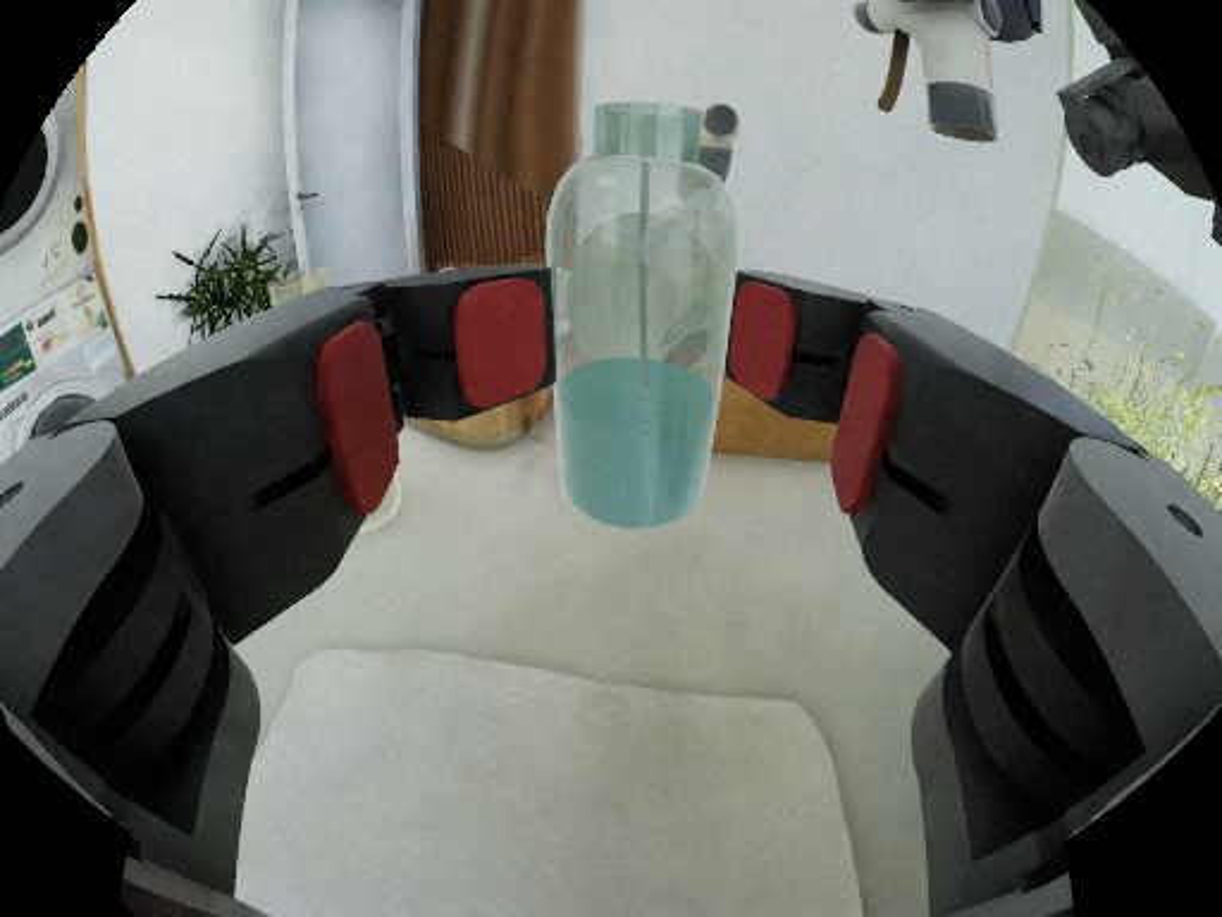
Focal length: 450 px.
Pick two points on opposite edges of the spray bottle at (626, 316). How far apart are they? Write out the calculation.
True size ≈ 5.3 cm
Edges: (553, 316), (729, 316)
Apparent size = 729 − 553 = 176 px
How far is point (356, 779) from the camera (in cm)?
13.4
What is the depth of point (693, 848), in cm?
12.5
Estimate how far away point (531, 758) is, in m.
0.154
